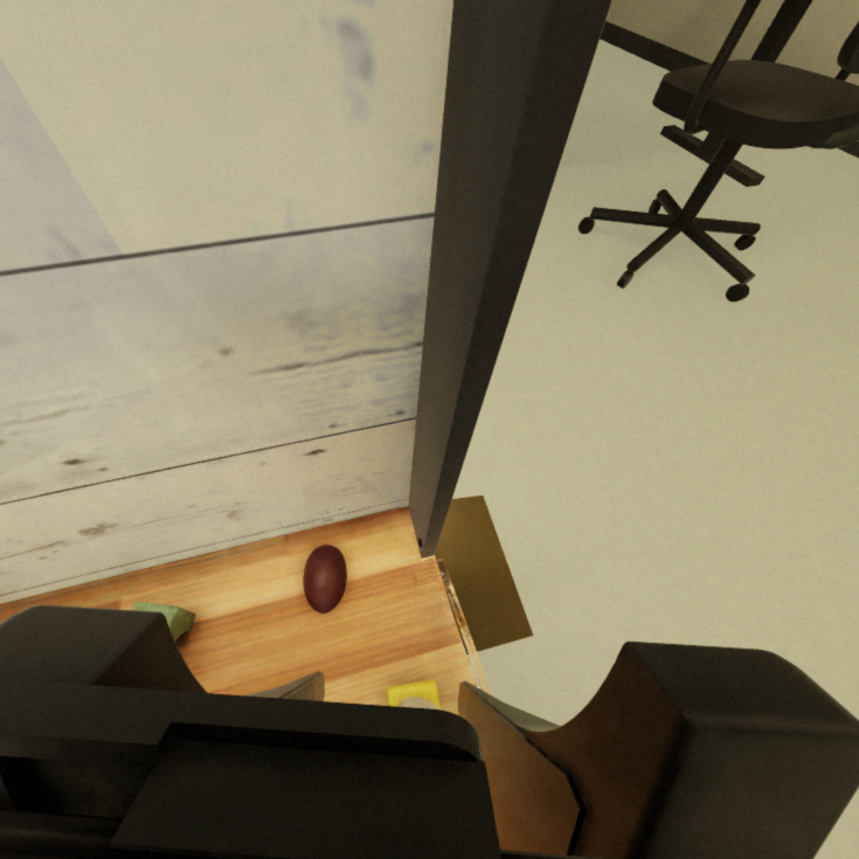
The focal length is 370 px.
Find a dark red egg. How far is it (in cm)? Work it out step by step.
Pixel: (320, 560)
Edge pixels: (324, 544), (324, 613)
Span in pixels = 613 - 544 = 69 px
Real span ~ 4.8 cm
Distance = focal length * real span / span in pixels = 370 * 4.8 / 69 = 25.7 cm
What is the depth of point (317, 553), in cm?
27.8
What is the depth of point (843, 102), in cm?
97.8
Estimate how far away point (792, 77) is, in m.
1.087
